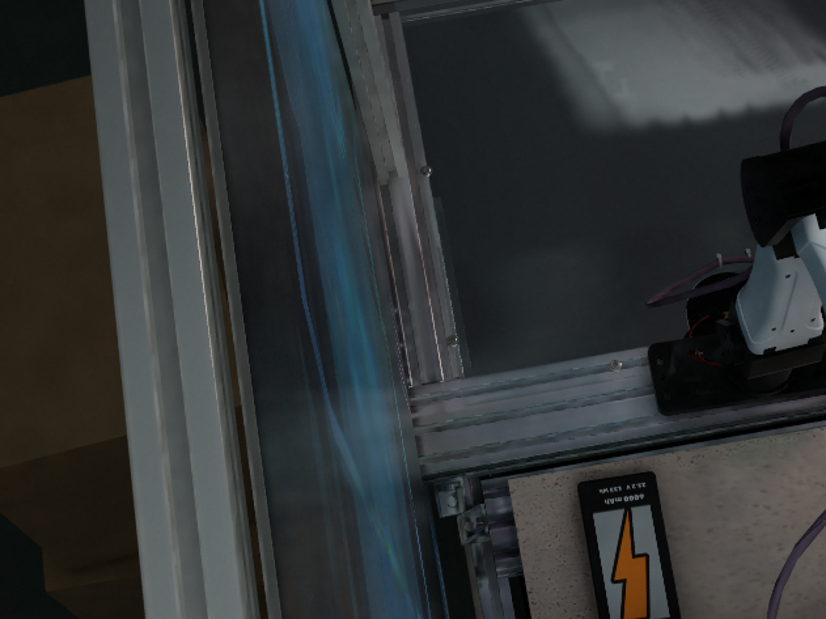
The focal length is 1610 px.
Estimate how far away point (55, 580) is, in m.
1.809
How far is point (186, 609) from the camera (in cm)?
49.6
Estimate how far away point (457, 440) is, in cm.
149.6
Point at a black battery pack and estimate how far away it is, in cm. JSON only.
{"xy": [632, 499], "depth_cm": 144.4}
